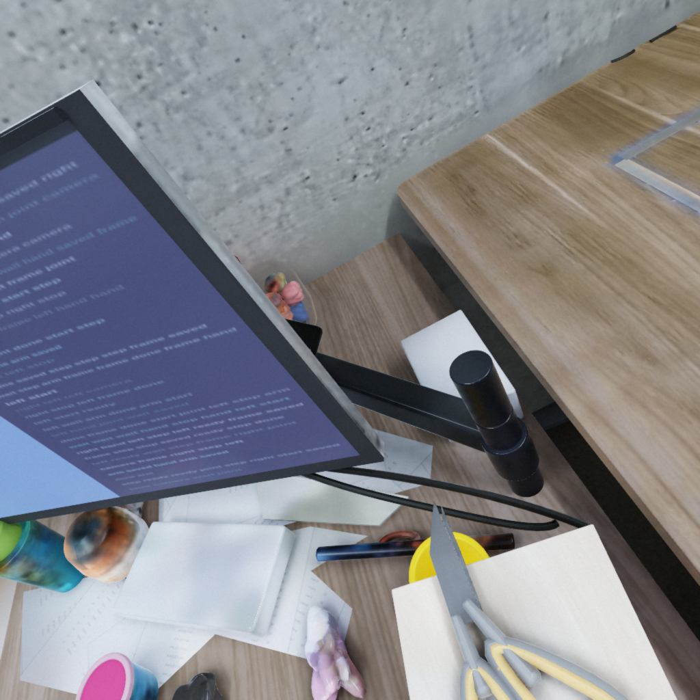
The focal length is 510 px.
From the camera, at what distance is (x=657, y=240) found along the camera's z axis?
572 mm

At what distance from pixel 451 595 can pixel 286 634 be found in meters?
0.301

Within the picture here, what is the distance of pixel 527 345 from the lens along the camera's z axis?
21.86 inches

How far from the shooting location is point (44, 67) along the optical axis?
25.61 inches

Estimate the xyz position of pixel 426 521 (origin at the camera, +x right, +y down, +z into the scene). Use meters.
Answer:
(0.085, 0.192, 0.570)

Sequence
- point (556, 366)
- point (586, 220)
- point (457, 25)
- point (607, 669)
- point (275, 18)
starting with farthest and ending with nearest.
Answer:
point (457, 25) > point (275, 18) > point (586, 220) > point (556, 366) > point (607, 669)

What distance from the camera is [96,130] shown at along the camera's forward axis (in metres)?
0.290

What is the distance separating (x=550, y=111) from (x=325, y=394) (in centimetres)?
66.7

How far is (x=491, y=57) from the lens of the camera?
784 mm

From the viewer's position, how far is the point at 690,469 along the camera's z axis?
16.31 inches

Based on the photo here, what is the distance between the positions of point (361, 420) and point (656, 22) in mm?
833

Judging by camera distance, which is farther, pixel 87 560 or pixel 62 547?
pixel 62 547

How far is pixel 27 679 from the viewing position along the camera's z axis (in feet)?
2.160

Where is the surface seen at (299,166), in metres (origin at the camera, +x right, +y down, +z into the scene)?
(-0.080, -0.294, 0.817)

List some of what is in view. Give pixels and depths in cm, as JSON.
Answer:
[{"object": "white box", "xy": [219, 572], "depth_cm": 60.3}, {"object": "scissors", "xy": [494, 679], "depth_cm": 29.1}, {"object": "dark blue pen", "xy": [388, 550], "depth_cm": 53.7}, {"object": "pink ornament", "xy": [319, 650], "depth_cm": 50.8}]

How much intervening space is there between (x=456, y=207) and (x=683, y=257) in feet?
1.036

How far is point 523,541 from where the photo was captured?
51.6 centimetres

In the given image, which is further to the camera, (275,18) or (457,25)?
(457,25)
